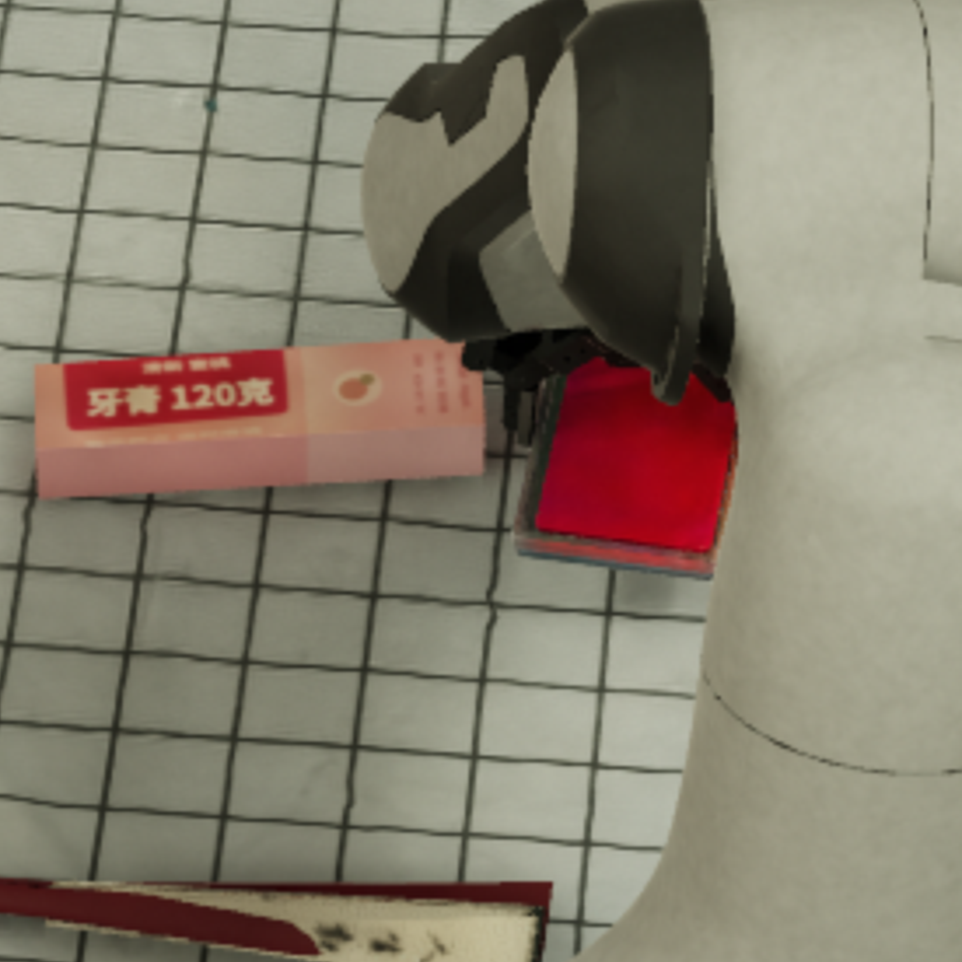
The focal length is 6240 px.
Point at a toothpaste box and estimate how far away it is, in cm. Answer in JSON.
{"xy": [239, 397], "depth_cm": 255.0}
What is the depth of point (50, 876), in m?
2.436
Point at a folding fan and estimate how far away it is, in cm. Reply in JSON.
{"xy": [372, 921], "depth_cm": 239.9}
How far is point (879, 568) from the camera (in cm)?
177.7
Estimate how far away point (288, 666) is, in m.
2.508
